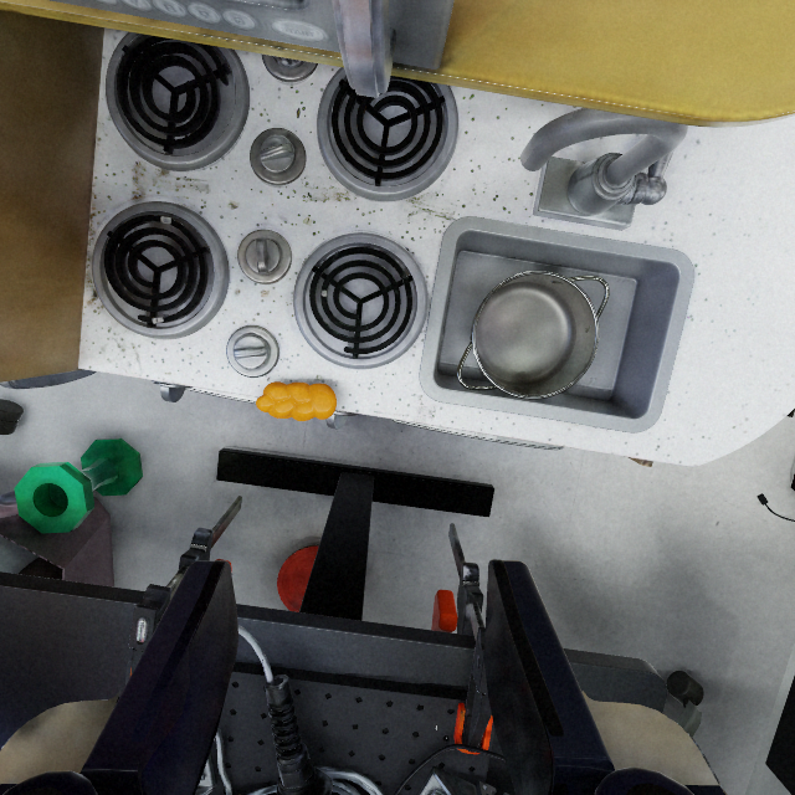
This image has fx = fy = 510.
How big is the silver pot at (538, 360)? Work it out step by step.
Physical size ≈ 13.2 cm
Edges: (521, 398), (543, 270)
Size in pixels = √((543 - 521)² + (398 - 270)²) = 130 px
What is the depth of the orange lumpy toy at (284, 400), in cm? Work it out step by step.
Physical size ≈ 8.2 cm
Edges: (255, 400), (336, 402)
Size in pixels = √((336 - 255)² + (402 - 400)²) = 81 px
Depth = focal length × physical size / size in pixels = 510 × 8.2 / 81 = 51.6 cm
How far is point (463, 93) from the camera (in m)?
0.488
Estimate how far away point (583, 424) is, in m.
0.532
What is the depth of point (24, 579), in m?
0.432
